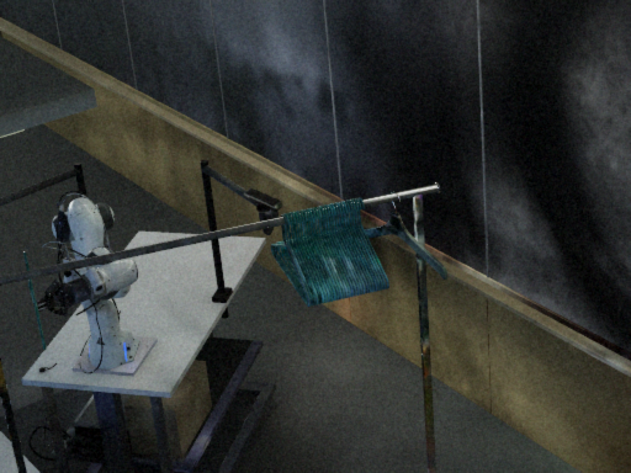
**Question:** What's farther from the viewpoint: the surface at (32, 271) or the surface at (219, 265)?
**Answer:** the surface at (219, 265)

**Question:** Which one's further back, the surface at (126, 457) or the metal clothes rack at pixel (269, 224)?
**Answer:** the surface at (126, 457)

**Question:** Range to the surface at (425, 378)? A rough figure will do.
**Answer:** roughly 4.6 metres

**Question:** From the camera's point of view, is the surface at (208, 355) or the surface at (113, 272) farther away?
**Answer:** the surface at (208, 355)

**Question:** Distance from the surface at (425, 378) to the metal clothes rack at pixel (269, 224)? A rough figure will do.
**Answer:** roughly 0.8 metres

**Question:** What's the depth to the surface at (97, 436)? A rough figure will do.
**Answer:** roughly 5.4 metres

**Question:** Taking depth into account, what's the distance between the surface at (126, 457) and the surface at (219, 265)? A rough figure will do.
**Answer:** roughly 0.8 metres

